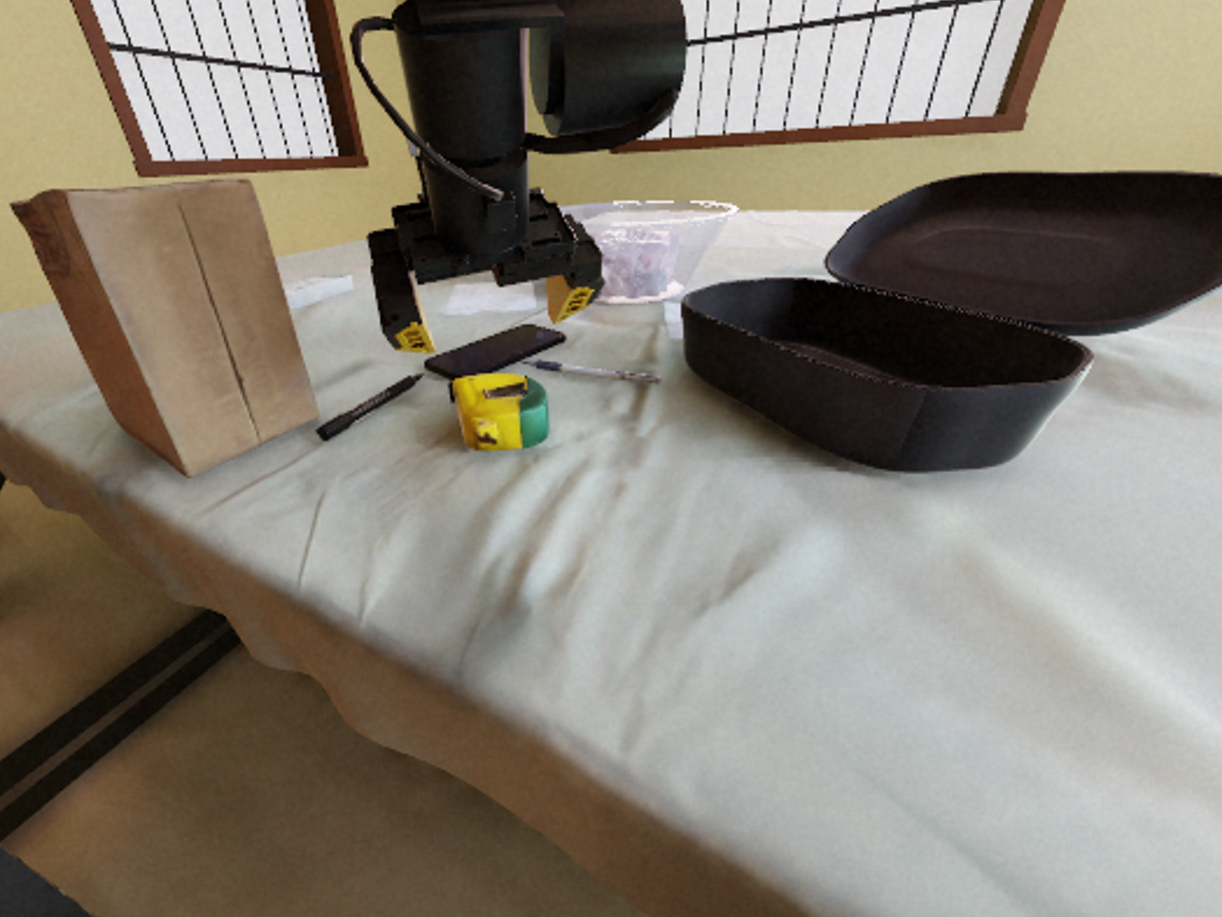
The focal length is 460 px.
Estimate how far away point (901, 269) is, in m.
0.509
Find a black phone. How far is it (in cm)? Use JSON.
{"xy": [495, 358], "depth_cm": 52.4}
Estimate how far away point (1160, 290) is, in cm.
36.2
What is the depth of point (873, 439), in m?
0.313
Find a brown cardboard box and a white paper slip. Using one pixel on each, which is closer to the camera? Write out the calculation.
Brown cardboard box: at (187, 288), depth: about 32.7 cm
White paper slip: at (467, 302), depth: about 77.0 cm
Comparison: 32.7 < 77.0
Closer to the camera: brown cardboard box
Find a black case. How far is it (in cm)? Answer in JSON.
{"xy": [943, 372], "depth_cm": 42.4}
